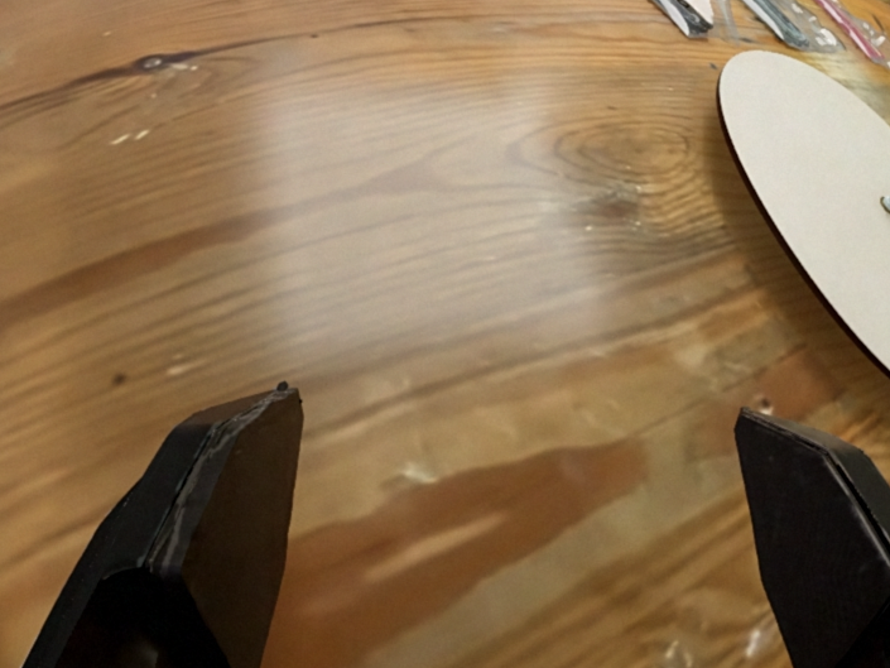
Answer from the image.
Measured against the claw, the point at (760, 154) lies right.
The point at (875, 356) is at a depth of 7.0 inches.
The distance separating the point at (814, 280) from the fingertips is 6.0 inches.
With respect to the fingers, the point at (875, 356) is located on the right.
